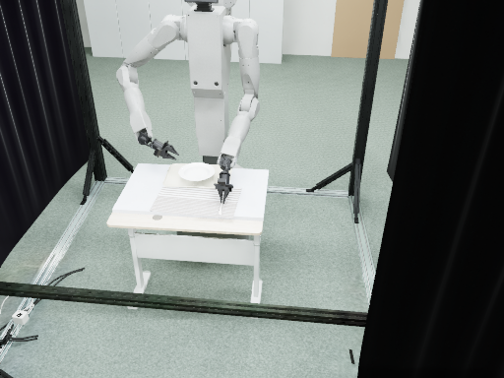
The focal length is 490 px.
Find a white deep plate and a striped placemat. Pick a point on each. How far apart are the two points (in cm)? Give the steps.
White deep plate: pixel (199, 171), depth ≈ 287.1 cm
Striped placemat: pixel (207, 199), depth ≈ 264.5 cm
Offset across the image ≈ 17.2 cm
Depth offset = 287.1 - 264.5 = 22.6 cm
Total distance = √(offset across the image² + depth offset²) = √(17.2² + 22.6²) = 28.4 cm
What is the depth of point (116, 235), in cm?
348.5
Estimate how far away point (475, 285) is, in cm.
150.8
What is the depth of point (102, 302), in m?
1.912
